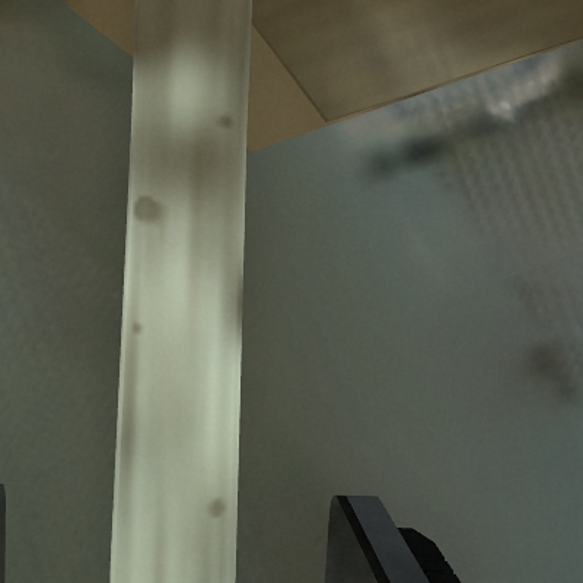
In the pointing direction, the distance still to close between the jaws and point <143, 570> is 0.4 in.
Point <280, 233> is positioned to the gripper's right.
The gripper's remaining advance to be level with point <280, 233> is 1.5 in.
